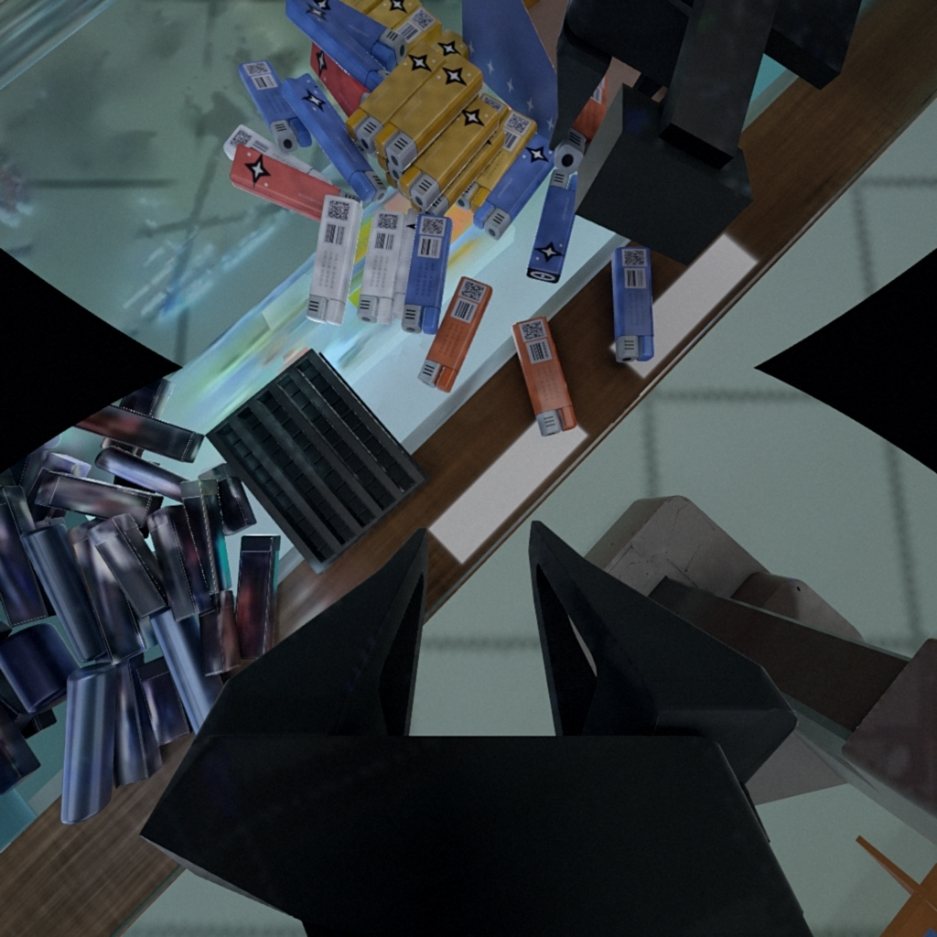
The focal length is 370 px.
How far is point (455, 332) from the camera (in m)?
0.259
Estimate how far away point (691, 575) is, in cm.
93.8
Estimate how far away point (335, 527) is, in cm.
25.3
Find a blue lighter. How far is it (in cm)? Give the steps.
Position in the image: (633, 296)
Edges: (630, 247), (635, 359)
Span in the image = sqrt((635 - 630)^2 + (359 - 247)^2) = 112 px
True span: about 8.3 cm
Distance from the camera = focal length * true span / span in the image = 370 * 8.3 / 112 = 27.4 cm
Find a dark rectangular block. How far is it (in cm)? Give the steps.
Position in the image: (183, 588)
Edges: (163, 507), (193, 615)
Span in the image = sqrt((193 - 163)^2 + (615 - 507)^2) = 112 px
True span: about 6.9 cm
Distance from the camera = focal length * true span / span in the image = 370 * 6.9 / 112 = 22.8 cm
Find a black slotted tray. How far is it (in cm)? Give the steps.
Position in the image: (363, 474)
Edges: (257, 391), (375, 527)
Span in the image = sqrt((375 - 257)^2 + (527 - 391)^2) = 180 px
True span: about 12.4 cm
Distance from the camera = focal length * true span / span in the image = 370 * 12.4 / 180 = 25.5 cm
